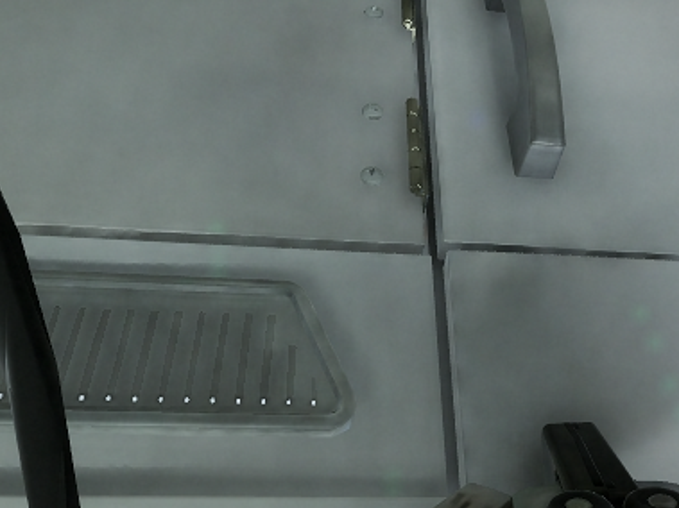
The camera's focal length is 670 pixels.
the spot at pixel <584, 165> depth from viewpoint: 231 mm
further back: the spot at pixel <574, 296> or the spot at pixel <244, 65>: the spot at pixel <244, 65>
the spot at pixel <316, 247> distance from lens: 213 mm
the spot at pixel <629, 498> depth from viewpoint: 115 mm
the spot at pixel <369, 135> distance to camera: 239 mm
the spot at pixel <669, 101> distance from lens: 256 mm
distance the spot at pixel <369, 135> to the spot at pixel <584, 165>: 77 mm
